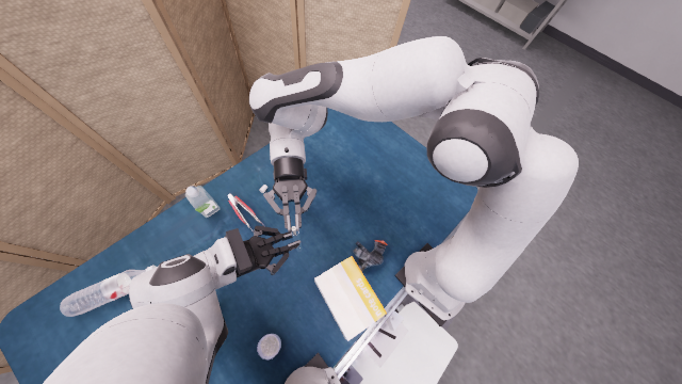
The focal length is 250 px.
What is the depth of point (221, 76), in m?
1.350
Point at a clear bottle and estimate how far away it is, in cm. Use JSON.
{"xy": [207, 210], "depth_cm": 84.1}
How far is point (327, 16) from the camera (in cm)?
105.7
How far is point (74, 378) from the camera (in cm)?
15.8
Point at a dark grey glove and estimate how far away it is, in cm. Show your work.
Position in the image: (364, 259)
Opposite edges: (358, 257), (385, 247)
Size in the image = √((385 − 358)² + (257 − 247)²) = 29 px
Physical size ≈ 10.3 cm
Distance from the camera = focal length × physical size ÷ size in the image = 250 × 10.3 ÷ 29 = 88.8 cm
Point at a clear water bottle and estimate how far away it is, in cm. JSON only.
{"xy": [119, 282], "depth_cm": 71.2}
